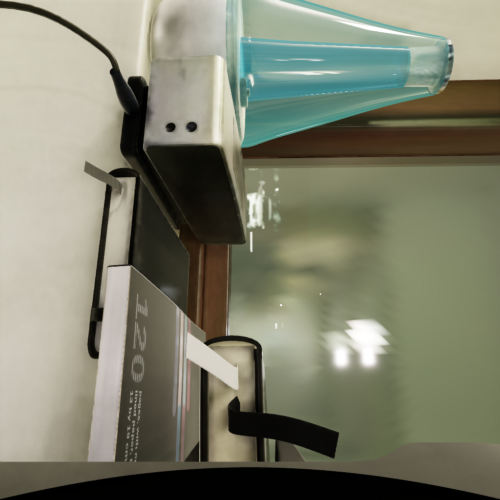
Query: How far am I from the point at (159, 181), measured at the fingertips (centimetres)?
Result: Something like 19.2 centimetres.
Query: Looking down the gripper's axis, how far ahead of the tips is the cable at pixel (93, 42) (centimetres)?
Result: Around 12.2 centimetres to go.
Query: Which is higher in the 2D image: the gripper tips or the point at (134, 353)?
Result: In the 2D image, the point at (134, 353) appears higher than the gripper tips.
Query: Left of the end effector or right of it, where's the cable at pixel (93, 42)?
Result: Pretty sure it's left.
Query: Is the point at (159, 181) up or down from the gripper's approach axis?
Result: It's up in the gripper's frame.
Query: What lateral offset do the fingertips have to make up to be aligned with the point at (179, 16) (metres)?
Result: About 0.045 metres left.
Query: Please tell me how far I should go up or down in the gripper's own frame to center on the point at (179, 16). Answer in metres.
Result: It's 0.171 metres up in the gripper's frame.
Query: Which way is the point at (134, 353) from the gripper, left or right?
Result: Left.
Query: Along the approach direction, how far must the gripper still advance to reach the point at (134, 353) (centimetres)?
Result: Approx. 4.7 centimetres.
